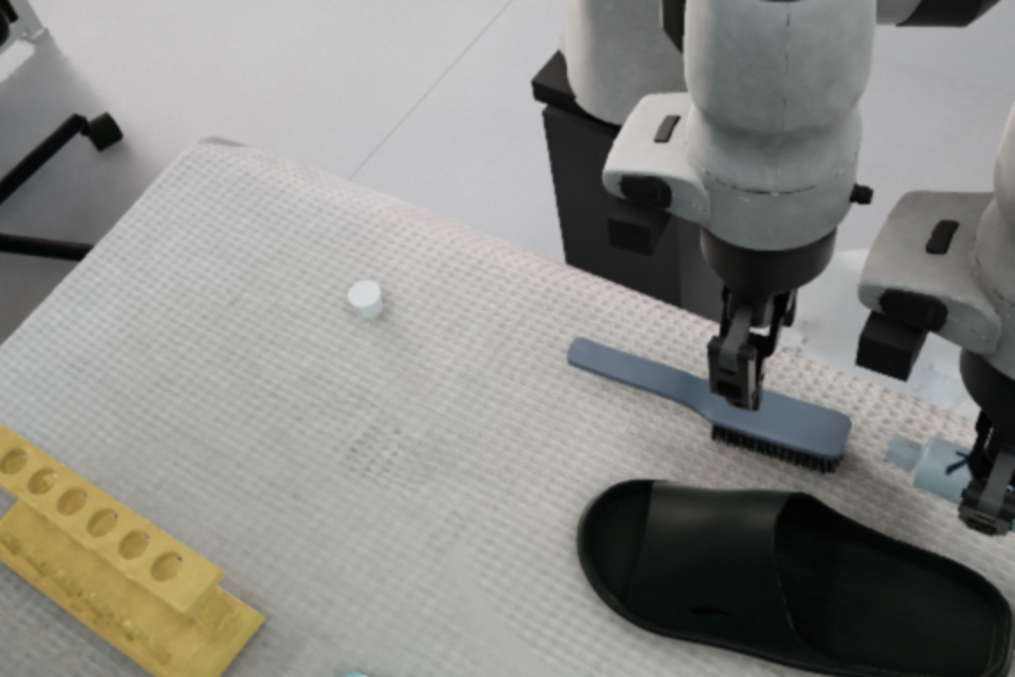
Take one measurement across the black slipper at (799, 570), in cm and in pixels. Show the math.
Real size ≈ 10.8 cm
Edges: (777, 665), (817, 499)
Apparent size = √((817 − 777)² + (665 − 499)²) = 171 px
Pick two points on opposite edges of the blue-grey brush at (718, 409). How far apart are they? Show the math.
Real size ≈ 19.8 cm
Edges: (570, 365), (844, 447)
Apparent size = √((844 − 570)² + (447 − 365)²) = 286 px
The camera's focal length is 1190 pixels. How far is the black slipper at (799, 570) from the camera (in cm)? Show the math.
Distance = focal length × real size / apparent size = 1190 × 10.8 / 171 = 75.2 cm
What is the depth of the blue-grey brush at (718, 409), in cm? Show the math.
Distance = focal length × real size / apparent size = 1190 × 19.8 / 286 = 82.4 cm
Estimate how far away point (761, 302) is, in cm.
67.8
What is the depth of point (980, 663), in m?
0.73
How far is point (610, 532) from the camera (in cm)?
83.0
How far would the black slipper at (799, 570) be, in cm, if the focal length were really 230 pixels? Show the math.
Distance = focal length × real size / apparent size = 230 × 10.8 / 171 = 14.5 cm
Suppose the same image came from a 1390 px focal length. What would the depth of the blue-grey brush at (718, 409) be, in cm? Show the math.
Distance = focal length × real size / apparent size = 1390 × 19.8 / 286 = 96.2 cm
